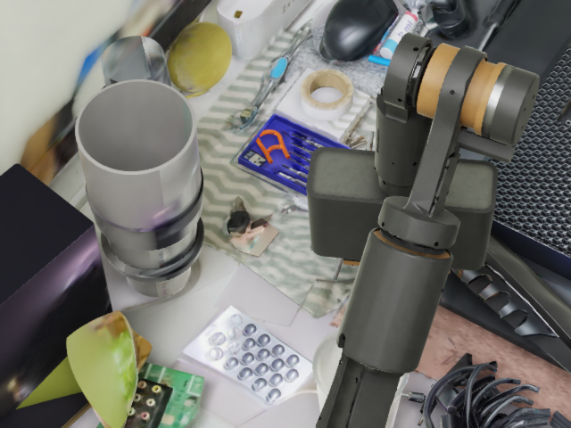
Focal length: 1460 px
1. Distance of the spot at (x=474, y=286) from the lens?
approximately 1.33 m
2. Guess how far the toothbrush located at (x=276, y=72) is from the lens.
approximately 1.52 m
3. depth of the yellow-green curved sheet located at (x=107, y=341)
approximately 1.26 m
4. Is the black computer mouse located at (x=354, y=24) more than 0.64 m from where the picture was taken?
yes
5. Now find how far the tumbler located at (x=119, y=135) is from the blue precision screwdriver case located at (x=281, y=121).
approximately 0.25 m
6. What is the depth value of the tumbler located at (x=119, y=135)?
approximately 1.29 m
7. Between the black computer mouse located at (x=354, y=24) and the spot at (x=159, y=257), what's the distance?
approximately 0.38 m
8. Need depth of the spot at (x=568, y=349) from the camera.
approximately 1.26 m
